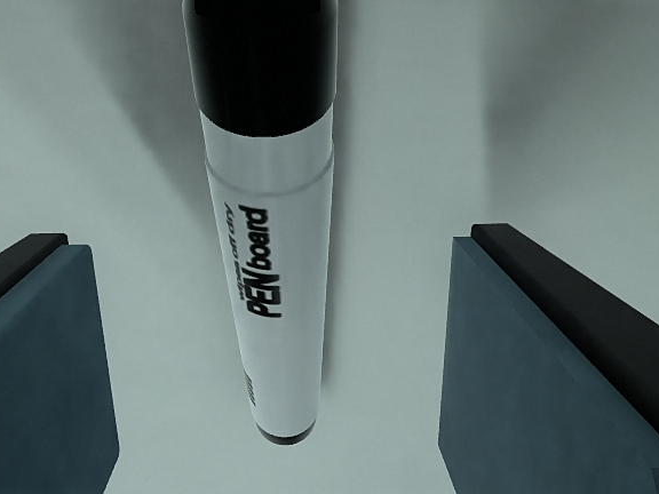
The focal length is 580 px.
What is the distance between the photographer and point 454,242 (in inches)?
2.59

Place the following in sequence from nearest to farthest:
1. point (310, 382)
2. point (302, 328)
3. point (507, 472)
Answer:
point (507, 472) < point (302, 328) < point (310, 382)

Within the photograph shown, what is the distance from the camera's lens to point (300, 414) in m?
0.127

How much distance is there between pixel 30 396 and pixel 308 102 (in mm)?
38

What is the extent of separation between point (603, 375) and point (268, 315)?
5.9 cm

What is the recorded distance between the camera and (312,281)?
0.290ft

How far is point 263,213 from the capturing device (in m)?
0.072

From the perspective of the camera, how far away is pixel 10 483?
1.76 inches

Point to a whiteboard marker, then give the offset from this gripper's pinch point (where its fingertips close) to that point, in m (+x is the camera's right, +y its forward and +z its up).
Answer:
(262, 234), offset (-0.002, 0.005, 0.014)

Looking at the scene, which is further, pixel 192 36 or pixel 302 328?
pixel 302 328

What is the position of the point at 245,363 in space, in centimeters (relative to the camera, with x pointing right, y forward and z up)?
(-1.6, 11.3, -2.3)

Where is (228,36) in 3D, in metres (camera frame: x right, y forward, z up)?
(-0.009, 0.053, 0.019)

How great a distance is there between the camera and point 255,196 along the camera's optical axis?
0.227ft

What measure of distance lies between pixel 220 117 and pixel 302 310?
0.131 ft

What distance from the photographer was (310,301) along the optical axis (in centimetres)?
9.2

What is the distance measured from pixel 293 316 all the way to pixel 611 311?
0.055 m

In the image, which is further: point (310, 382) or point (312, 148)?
point (310, 382)

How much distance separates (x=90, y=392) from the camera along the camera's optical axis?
0.206 feet
